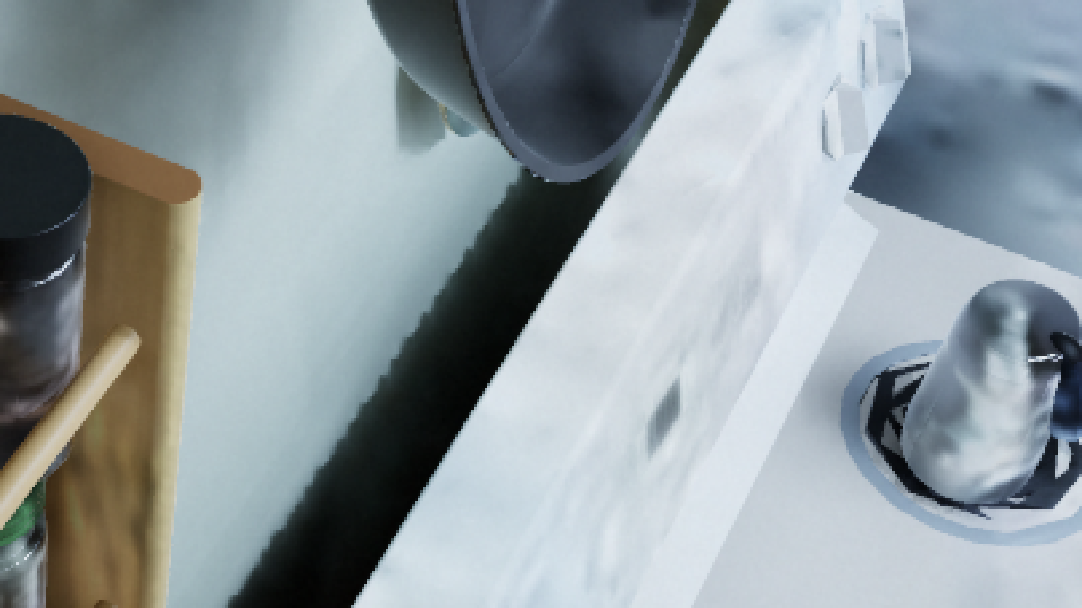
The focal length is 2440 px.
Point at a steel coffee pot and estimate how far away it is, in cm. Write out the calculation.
Pixel: (1013, 357)
Edge pixels: (954, 500), (1063, 297)
Apparent size = √((1063 - 954)² + (500 - 297)²) = 230 px
True size ≈ 14.6 cm
Depth = focal length × true size / apparent size = 2440 × 14.6 / 230 = 154.9 cm
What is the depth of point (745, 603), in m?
1.487
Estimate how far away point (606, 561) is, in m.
1.290
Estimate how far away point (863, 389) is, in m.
1.621
